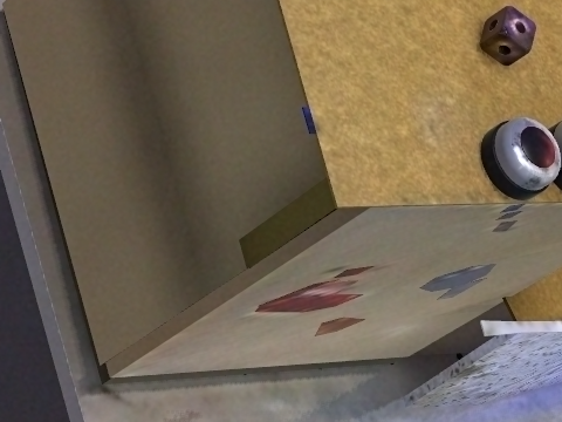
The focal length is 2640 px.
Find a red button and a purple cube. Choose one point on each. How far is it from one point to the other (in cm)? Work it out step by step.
Red button: pixel (529, 179), depth ≈ 227.8 cm
Purple cube: pixel (502, 40), depth ≈ 233.5 cm
Gap across the image ≈ 12.6 cm
Depth gap = 233.5 - 227.8 = 5.7 cm
Straight-line distance = √(gap across the image² + depth gap²) = √(12.6² + 5.7²) = 13.8 cm
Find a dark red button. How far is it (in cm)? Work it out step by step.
Location: (541, 156)
Edges: (528, 127), (547, 167)
Apparent size = √((547 - 528)² + (167 - 127)²) = 44 px
True size ≈ 3.9 cm
Depth = focal length × true size / apparent size = 2640 × 3.9 / 44 = 234.0 cm
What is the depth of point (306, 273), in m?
2.327
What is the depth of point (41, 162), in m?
2.549
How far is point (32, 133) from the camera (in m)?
2.557
